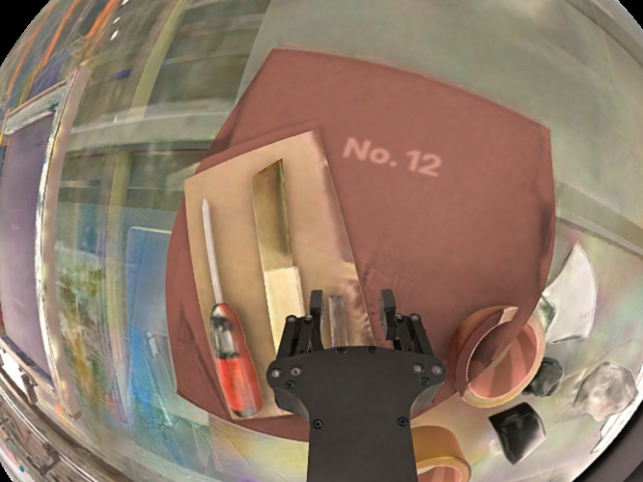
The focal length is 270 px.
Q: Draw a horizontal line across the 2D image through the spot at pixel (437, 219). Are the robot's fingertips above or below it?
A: below
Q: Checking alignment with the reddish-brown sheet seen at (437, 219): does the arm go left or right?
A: right
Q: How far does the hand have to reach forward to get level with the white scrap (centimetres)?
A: approx. 3.9 cm
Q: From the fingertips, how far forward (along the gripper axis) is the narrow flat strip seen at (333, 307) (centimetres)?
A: approx. 2.8 cm
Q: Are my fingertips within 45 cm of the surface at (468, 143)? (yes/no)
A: yes
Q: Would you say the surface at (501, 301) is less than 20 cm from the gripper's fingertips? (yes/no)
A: yes
